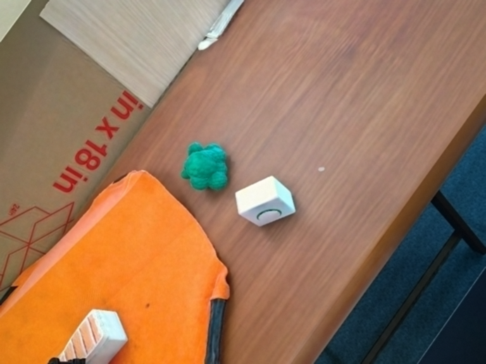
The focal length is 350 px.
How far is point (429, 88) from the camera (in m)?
0.27
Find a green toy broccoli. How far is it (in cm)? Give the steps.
Position in the image: (207, 160)
Opposite edges: (204, 148), (204, 189)
Size in the image = 189 − 148 = 41 px
Physical size ≈ 4.2 cm
Depth = focal length × physical size / size in the image = 350 × 4.2 / 41 = 35.9 cm
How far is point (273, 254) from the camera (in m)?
0.29
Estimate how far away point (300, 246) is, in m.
0.28
